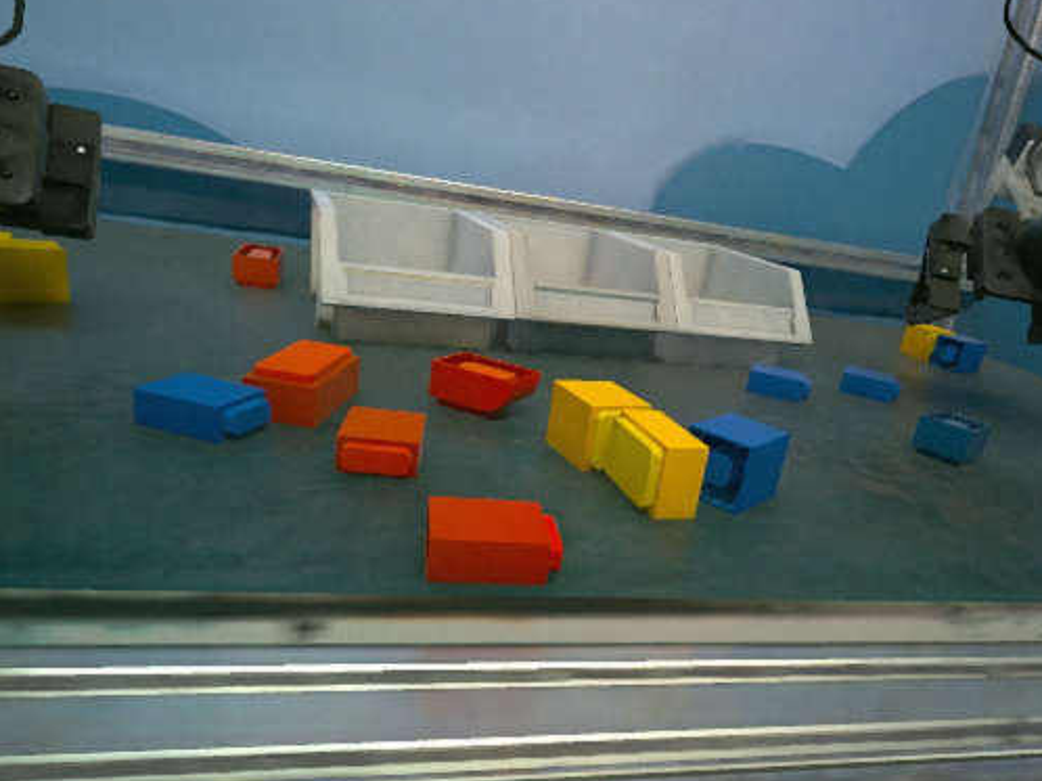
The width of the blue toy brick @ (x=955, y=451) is 4 centimeters.
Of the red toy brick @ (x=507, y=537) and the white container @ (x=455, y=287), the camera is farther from the white container.
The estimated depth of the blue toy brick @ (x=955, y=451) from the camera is 46 centimeters.
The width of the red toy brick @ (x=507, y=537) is 4 centimeters.
